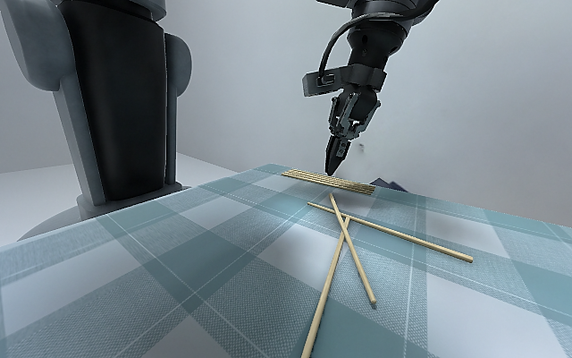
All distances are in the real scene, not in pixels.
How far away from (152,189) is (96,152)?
0.165m

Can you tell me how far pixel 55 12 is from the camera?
0.297m

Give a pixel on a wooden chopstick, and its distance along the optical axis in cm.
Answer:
(340, 217), 25.6 cm

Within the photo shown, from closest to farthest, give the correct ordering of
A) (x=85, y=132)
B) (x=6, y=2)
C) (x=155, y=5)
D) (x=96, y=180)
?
1. (x=6, y=2)
2. (x=155, y=5)
3. (x=85, y=132)
4. (x=96, y=180)

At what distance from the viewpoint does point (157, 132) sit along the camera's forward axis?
0.488 meters

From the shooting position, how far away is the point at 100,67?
350 mm

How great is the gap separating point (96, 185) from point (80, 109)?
0.610ft

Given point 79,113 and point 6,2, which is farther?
point 79,113

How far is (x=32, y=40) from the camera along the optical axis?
0.945 ft

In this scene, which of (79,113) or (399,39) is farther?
(79,113)

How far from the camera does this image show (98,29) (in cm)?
32.8

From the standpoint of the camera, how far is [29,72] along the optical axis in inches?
12.55

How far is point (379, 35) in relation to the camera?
22.6cm

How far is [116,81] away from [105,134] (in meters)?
0.119

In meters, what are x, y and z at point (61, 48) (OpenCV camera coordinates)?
(-0.366, -0.212, 0.311)

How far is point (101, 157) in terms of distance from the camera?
17.55 inches

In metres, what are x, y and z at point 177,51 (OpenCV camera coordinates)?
(-0.253, -0.296, 0.444)

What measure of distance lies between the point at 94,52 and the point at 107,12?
0.233ft
